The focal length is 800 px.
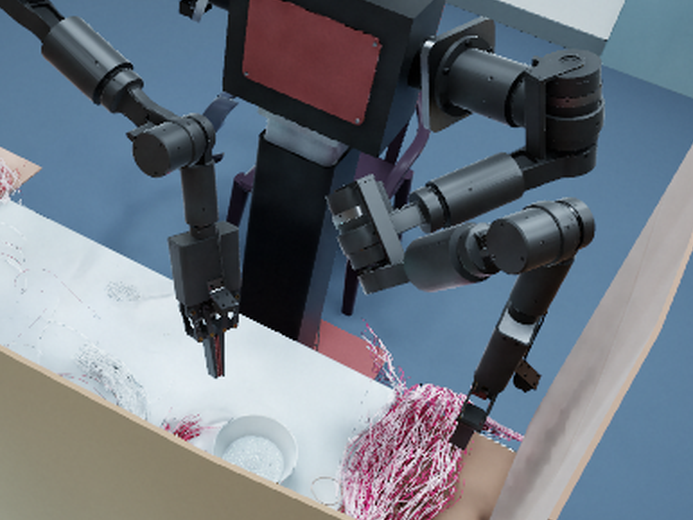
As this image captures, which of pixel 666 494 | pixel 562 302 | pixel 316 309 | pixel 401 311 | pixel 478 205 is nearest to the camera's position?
pixel 478 205

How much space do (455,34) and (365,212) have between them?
349 mm

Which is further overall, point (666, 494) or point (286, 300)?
point (666, 494)

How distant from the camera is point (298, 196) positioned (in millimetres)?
1495

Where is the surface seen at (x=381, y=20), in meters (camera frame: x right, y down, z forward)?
(0.053, -0.364, 1.201)

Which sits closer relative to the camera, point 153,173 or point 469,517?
point 153,173

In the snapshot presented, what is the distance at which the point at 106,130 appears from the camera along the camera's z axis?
263.8 cm

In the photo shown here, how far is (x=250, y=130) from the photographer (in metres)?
2.779

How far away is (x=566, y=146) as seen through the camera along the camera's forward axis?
112.8cm

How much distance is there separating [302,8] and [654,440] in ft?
4.967

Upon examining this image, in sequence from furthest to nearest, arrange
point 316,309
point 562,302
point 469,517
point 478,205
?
1. point 562,302
2. point 316,309
3. point 469,517
4. point 478,205

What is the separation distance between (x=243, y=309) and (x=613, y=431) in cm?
104.6

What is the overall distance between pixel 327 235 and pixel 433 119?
0.420m

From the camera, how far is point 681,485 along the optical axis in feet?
6.684

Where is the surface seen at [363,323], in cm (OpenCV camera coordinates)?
(4.7, 17.7, 223.0)

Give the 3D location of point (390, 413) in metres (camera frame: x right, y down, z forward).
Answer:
(0.071, 0.249, 1.308)

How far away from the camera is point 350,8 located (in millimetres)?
1211

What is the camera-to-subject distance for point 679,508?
1987mm

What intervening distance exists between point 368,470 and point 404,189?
1.193 metres

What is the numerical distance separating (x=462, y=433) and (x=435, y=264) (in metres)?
0.239

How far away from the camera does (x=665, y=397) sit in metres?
2.237

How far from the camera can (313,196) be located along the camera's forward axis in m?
1.479

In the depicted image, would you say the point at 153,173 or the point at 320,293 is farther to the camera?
the point at 320,293
